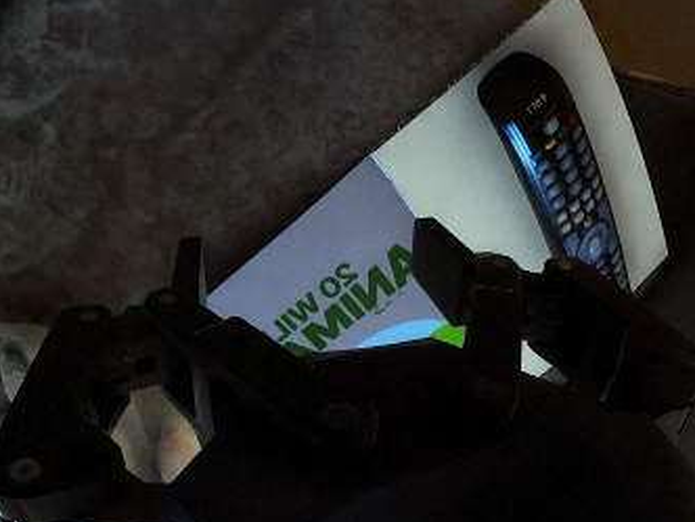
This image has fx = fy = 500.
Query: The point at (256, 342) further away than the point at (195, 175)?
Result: no
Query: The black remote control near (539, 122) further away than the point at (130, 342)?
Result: yes
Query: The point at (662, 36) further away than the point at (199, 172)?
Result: yes
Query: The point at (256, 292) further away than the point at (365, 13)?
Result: yes
